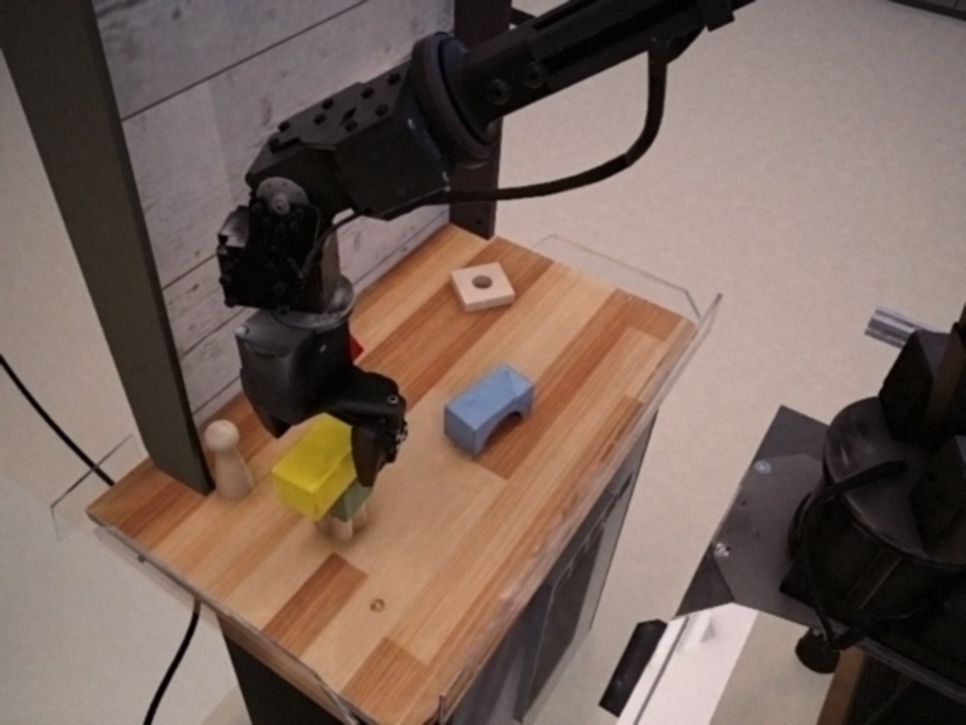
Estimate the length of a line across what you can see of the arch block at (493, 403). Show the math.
True size ≈ 6.6 cm
Edges: (450, 437), (526, 379)
Apparent size = √((526 − 450)² + (437 − 379)²) = 96 px
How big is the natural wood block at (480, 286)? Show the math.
True size ≈ 4.5 cm
Edges: (455, 292), (508, 281)
Apparent size = √((508 − 455)² + (292 − 281)²) = 54 px
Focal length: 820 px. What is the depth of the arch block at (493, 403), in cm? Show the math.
Distance = focal length × true size / apparent size = 820 × 6.6 / 96 = 56.4 cm
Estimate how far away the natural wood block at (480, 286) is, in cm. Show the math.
Distance = focal length × true size / apparent size = 820 × 4.5 / 54 = 68.3 cm
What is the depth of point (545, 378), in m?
0.611
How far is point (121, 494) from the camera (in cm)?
52.1
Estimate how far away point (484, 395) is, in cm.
55.4
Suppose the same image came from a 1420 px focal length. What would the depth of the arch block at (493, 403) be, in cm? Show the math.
Distance = focal length × true size / apparent size = 1420 × 6.6 / 96 = 97.6 cm
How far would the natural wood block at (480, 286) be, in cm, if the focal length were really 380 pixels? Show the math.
Distance = focal length × true size / apparent size = 380 × 4.5 / 54 = 31.7 cm
